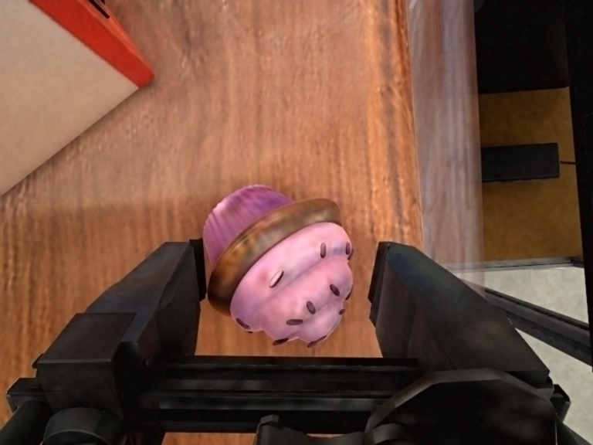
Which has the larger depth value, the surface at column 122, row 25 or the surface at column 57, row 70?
The surface at column 122, row 25.
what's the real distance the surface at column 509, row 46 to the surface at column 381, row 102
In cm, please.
Roughly 44 cm.
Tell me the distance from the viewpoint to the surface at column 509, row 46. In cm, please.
Roughly 45 cm.
